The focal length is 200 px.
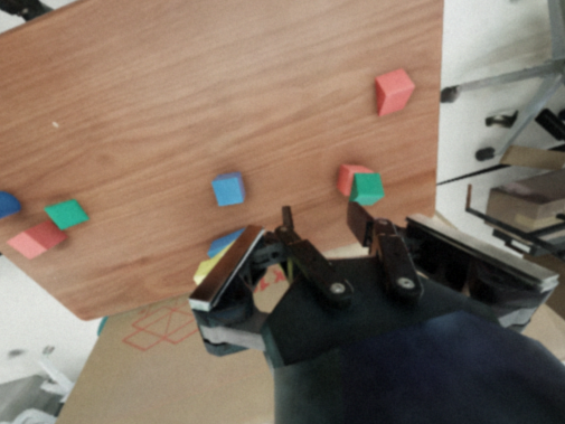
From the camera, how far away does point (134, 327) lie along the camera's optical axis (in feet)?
1.06

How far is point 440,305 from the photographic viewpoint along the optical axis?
71 millimetres

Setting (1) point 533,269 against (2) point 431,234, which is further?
(2) point 431,234

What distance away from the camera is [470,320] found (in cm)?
3.9

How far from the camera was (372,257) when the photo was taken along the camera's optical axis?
0.325ft

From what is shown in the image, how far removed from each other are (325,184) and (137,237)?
10.48 inches

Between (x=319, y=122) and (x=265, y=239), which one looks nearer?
(x=265, y=239)

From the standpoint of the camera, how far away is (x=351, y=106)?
0.22m

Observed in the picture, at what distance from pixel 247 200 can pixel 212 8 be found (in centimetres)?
18.8

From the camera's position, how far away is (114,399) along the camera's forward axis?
0.25 meters

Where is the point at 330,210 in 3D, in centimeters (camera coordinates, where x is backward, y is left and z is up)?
(-27.4, -6.7, 0.1)

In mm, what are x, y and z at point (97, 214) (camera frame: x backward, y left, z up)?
(-252, 238, -3)

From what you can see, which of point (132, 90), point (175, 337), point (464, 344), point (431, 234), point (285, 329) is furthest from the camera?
point (175, 337)

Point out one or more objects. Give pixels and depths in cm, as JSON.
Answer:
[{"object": "blue cube", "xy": [225, 186], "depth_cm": 21.8}, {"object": "grey chair", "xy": [552, 69], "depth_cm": 74.6}]

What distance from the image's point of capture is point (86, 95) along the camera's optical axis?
0.20 m

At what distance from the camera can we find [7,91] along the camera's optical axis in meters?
0.19

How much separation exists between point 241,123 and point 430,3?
0.695 feet

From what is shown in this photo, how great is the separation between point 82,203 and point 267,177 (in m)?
0.23
